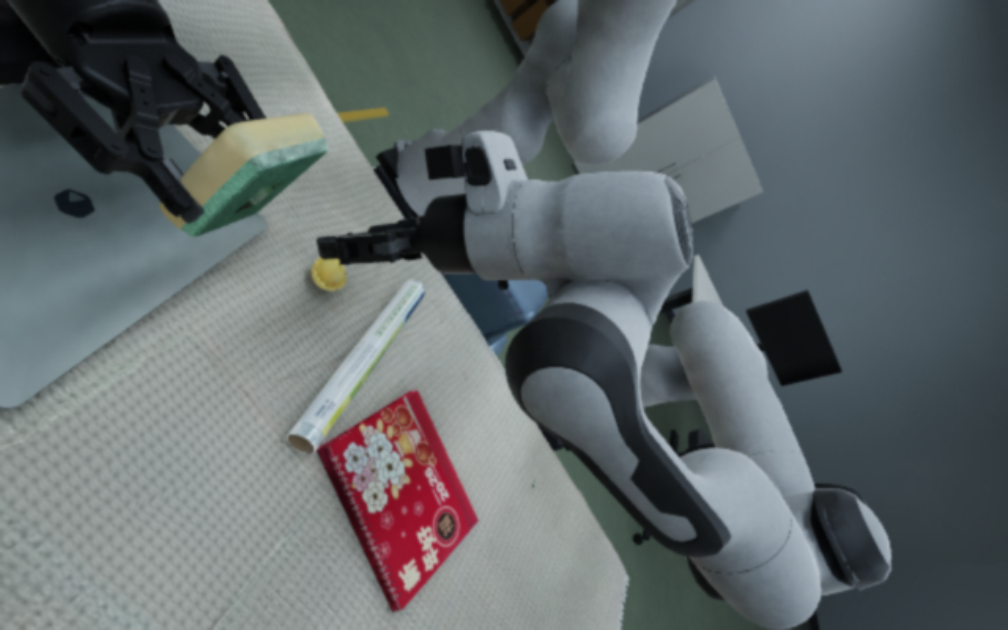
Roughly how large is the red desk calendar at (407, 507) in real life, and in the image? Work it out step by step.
Physical size ≈ 20.8 cm
Edge pixels: (366, 419), (437, 570)
Size in pixels = √((437 − 366)² + (570 − 419)²) = 167 px
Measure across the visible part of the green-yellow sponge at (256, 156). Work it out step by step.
Physical size ≈ 12.1 cm
Edge pixels: (177, 226), (307, 113)
Size in pixels = √((307 − 177)² + (226 − 113)²) = 172 px
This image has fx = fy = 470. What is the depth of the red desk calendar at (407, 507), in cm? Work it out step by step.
Depth = focal length × physical size ÷ size in pixels = 470 × 20.8 ÷ 167 = 58.5 cm
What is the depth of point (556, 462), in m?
0.918
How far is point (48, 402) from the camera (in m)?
0.370
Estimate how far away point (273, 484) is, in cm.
48.4
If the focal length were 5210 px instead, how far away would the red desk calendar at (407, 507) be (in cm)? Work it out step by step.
Depth = focal length × physical size ÷ size in pixels = 5210 × 20.8 ÷ 167 = 648.9 cm
